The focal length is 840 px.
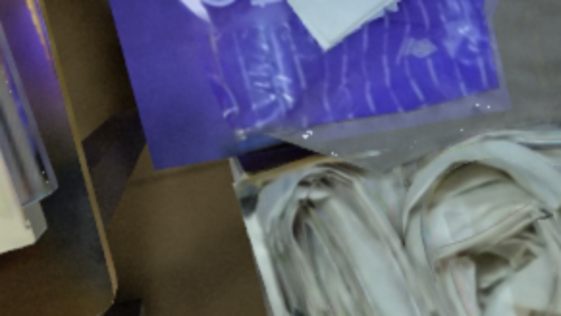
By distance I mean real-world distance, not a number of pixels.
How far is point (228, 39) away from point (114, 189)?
0.594ft

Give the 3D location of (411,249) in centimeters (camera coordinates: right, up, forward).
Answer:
(10.8, -7.6, 71.3)

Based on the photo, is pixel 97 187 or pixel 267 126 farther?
pixel 267 126

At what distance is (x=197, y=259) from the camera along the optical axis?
1180mm

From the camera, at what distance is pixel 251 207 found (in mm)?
726

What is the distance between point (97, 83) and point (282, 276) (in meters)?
0.52

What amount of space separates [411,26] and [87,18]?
53.2cm

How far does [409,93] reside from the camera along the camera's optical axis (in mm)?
750

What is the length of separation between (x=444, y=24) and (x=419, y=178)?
0.15 meters

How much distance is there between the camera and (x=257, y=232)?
727 mm

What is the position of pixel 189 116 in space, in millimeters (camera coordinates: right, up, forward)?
(-80, 36, 737)

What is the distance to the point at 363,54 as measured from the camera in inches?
29.31

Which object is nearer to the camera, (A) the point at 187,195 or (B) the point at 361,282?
(B) the point at 361,282

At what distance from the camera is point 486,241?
27.99 inches

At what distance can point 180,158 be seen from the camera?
74.5 centimetres

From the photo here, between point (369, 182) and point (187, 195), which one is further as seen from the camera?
point (187, 195)

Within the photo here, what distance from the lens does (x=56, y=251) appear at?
0.41 meters
